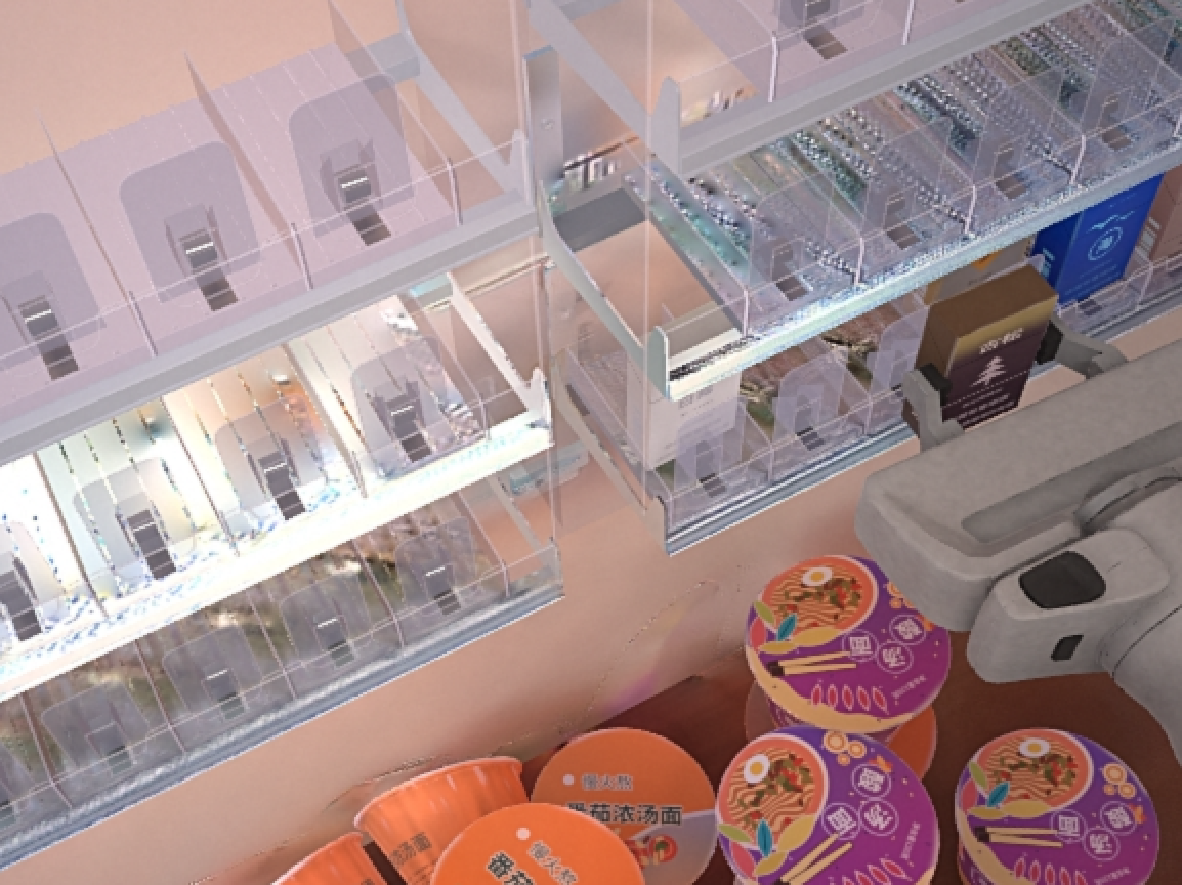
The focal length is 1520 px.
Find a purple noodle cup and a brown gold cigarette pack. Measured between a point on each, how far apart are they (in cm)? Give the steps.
Purple noodle cup: at (1019, 795), depth ~ 107.7 cm
Brown gold cigarette pack: at (996, 357), depth ~ 72.8 cm
Offset in the image plane ~ 31.6 cm
Depth offset = 107.7 - 72.8 = 34.9 cm
Total distance = sqrt(offset in the image plane**2 + depth offset**2) = sqrt(31.6**2 + 34.9**2) = 47.1 cm
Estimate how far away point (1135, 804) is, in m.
1.066
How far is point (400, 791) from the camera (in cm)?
110.0
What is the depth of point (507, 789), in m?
1.124
